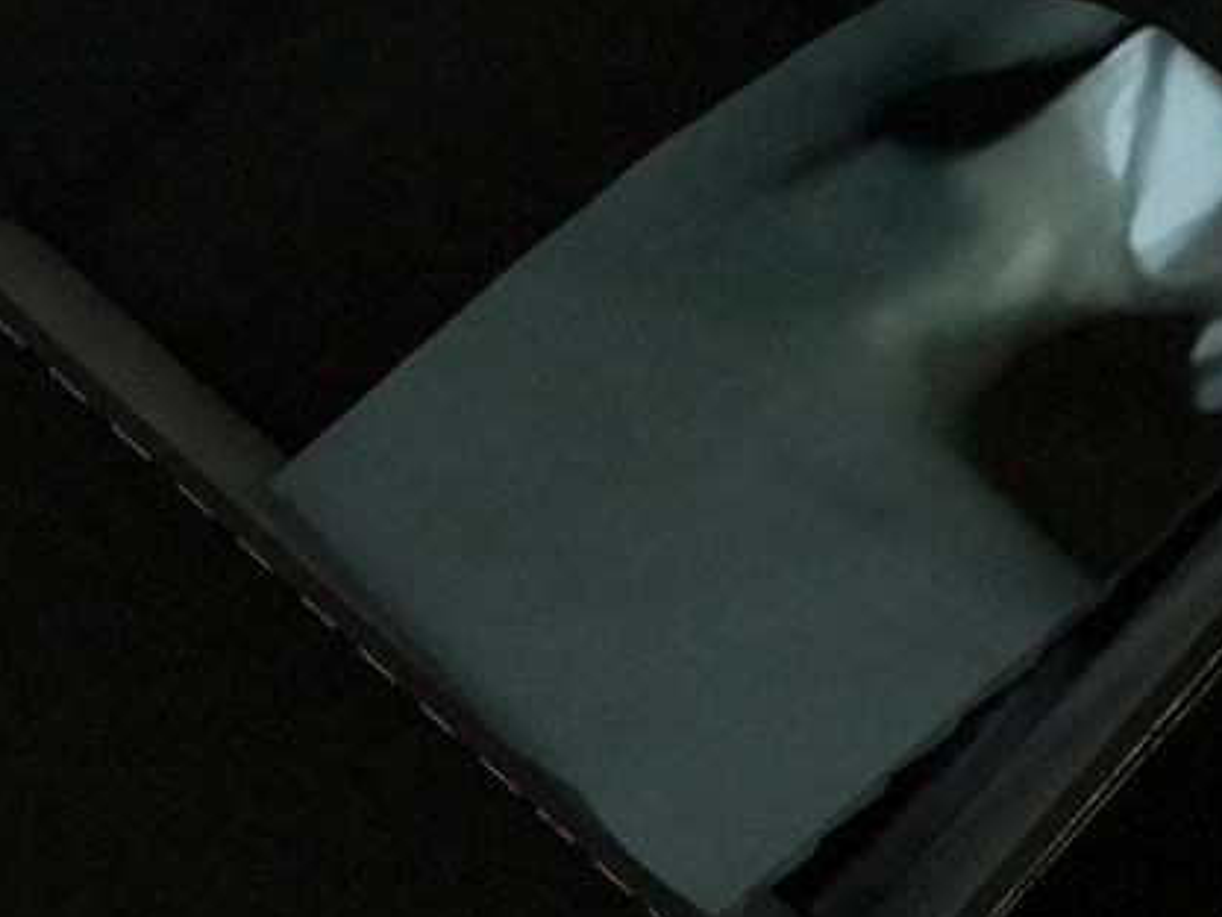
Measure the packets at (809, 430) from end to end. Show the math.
Actual size ~ 22.7 cm
Endpoints: (486, 719), (1215, 68)
Apparent size = sqrt((1215 - 486)**2 + (719 - 68)**2) = 977 px
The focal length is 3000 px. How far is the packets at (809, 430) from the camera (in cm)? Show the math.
Depth = focal length * actual size / apparent size = 3000 * 22.7 / 977 = 69.7 cm
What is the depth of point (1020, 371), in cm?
67.7
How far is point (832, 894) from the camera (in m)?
0.739
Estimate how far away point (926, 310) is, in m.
0.680
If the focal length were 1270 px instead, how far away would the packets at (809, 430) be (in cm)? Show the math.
Depth = focal length * actual size / apparent size = 1270 * 22.7 / 977 = 29.5 cm
